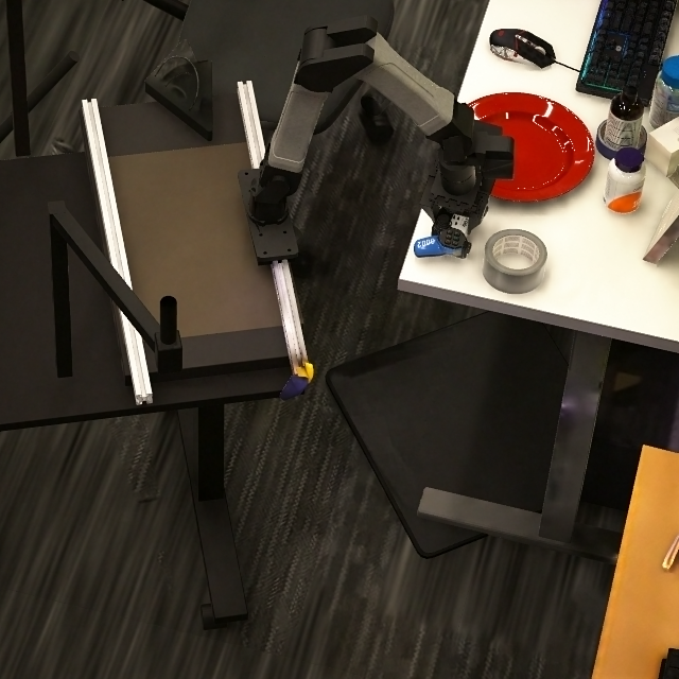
How long is the computer mouse seen at (527,46) from one end to the other? Reply in plain English. -> The length of the computer mouse seen at (527,46) is about 0.12 m.
Does the grey tape roll seen at (501,241) measure less than 0.076 m from side to side? Reply YES or NO. -> NO
Teleop here, how wide is the computer mouse seen at (527,46) so I can set the jaws? Reply in plain English. -> The estimated width of the computer mouse seen at (527,46) is 0.06 m.
